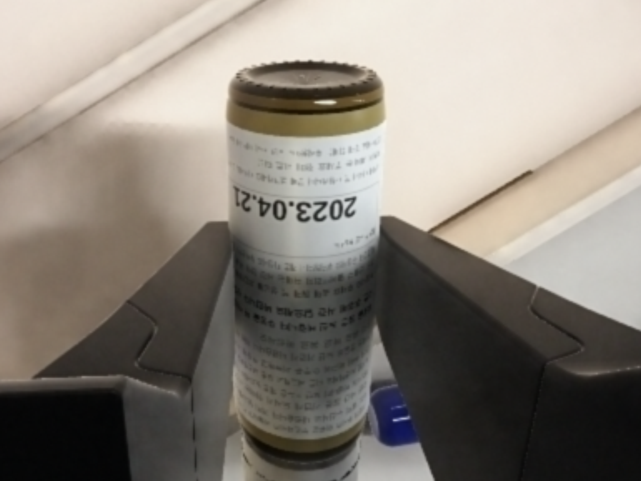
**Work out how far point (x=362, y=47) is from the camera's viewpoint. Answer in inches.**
6.9

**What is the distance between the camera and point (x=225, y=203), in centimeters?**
17.9

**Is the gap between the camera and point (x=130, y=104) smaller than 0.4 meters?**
Yes

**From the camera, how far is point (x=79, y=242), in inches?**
6.8

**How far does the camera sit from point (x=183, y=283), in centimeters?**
8.0

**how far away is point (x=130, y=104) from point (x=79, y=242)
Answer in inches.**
1.6

